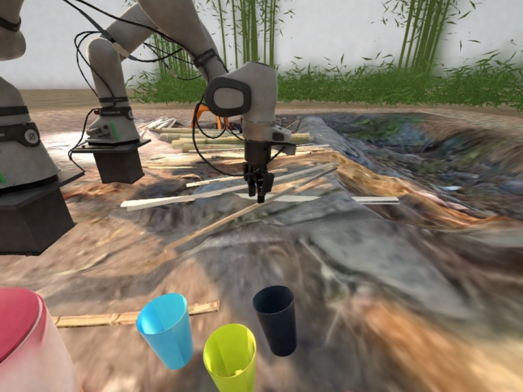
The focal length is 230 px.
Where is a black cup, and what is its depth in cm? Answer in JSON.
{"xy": [278, 334], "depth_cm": 37.3}
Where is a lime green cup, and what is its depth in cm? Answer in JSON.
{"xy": [230, 348], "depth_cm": 35.7}
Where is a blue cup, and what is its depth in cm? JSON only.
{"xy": [161, 334], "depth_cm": 33.1}
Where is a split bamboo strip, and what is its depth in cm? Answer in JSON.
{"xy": [62, 322], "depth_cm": 44.5}
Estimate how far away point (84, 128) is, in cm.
102.5
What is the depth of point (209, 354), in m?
0.323
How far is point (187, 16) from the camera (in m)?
0.508
